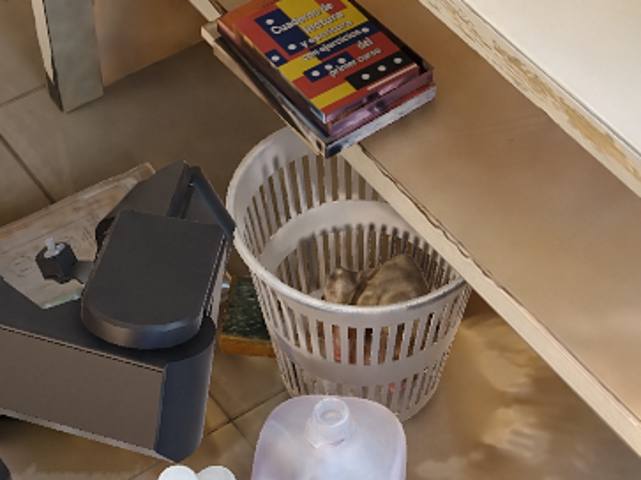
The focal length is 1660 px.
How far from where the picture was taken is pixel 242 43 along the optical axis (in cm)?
169.6

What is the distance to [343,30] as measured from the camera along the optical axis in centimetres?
168.7

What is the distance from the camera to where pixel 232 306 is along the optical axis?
199.6cm

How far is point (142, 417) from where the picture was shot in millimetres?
1111

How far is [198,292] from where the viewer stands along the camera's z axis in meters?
1.145

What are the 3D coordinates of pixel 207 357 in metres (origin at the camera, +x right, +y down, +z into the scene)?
(-0.076, 0.079, 1.126)

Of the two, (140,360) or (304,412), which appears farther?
(304,412)

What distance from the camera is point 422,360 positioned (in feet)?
5.919

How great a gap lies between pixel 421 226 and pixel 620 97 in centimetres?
46.2

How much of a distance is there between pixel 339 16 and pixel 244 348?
46.2 cm

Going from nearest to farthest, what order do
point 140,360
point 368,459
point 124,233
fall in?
point 140,360 → point 124,233 → point 368,459

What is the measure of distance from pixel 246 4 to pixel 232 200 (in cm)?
20.5

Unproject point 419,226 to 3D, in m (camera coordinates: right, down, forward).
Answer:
(0.097, -0.013, 1.635)

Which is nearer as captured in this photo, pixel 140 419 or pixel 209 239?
pixel 140 419

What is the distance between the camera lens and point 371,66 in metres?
1.653

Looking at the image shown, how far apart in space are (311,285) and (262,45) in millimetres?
410

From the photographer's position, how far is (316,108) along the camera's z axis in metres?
1.617
